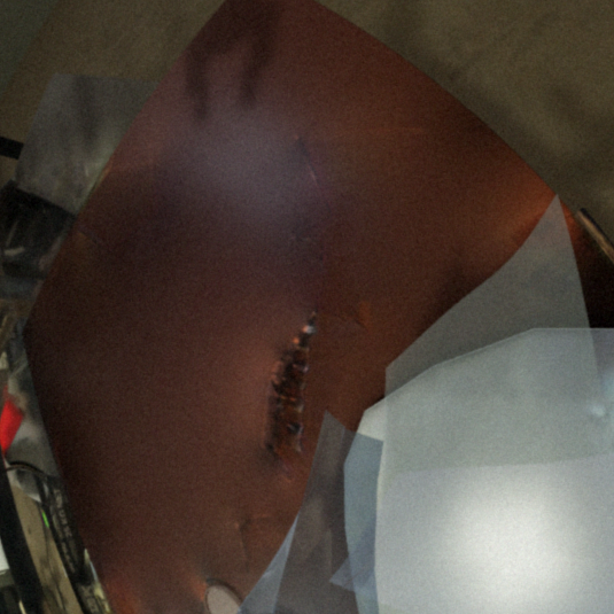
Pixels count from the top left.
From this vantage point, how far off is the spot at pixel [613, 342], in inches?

Its depth is about 5.9 in.

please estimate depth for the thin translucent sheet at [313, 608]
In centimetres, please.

11.4 cm.

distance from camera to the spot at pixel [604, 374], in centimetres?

I'd estimate 15.1 cm.

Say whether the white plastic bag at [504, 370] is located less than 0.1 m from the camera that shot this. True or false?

False.

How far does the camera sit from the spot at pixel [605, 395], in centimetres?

14.9 cm.

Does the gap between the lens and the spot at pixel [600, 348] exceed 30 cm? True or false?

False.

